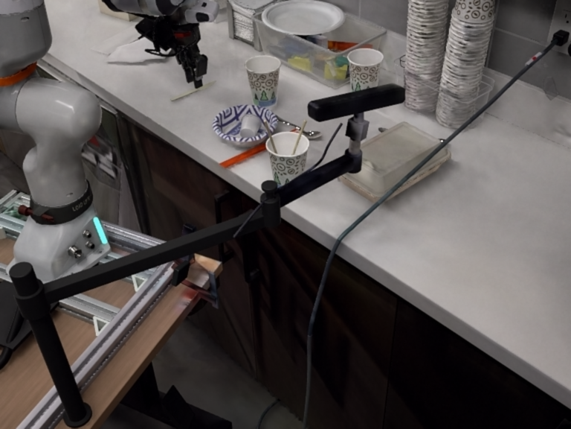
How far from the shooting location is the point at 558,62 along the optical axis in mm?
1450

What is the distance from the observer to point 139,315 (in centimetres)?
129.6

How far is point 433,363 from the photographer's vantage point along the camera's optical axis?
128.8 centimetres

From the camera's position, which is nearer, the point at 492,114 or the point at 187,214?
the point at 492,114

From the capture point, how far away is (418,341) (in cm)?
129.2

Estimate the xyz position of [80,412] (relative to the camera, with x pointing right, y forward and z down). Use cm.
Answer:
(-34.5, 113.0, 33.4)

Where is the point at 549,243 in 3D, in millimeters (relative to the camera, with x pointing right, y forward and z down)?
(504, 1277, 55)

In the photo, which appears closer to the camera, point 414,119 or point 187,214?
point 414,119

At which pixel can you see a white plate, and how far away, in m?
(305,21), 1.831 m

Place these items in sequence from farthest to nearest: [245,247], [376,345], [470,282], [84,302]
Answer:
[245,247] → [376,345] → [84,302] → [470,282]

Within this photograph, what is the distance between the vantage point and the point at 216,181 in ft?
5.242

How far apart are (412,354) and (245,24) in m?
1.071

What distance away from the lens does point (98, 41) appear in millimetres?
2004

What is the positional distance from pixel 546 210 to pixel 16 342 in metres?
1.057

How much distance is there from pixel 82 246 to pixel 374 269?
598 mm

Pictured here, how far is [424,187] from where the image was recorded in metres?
1.419

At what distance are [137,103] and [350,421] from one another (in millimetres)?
966

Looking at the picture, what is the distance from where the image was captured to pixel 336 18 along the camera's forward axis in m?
1.819
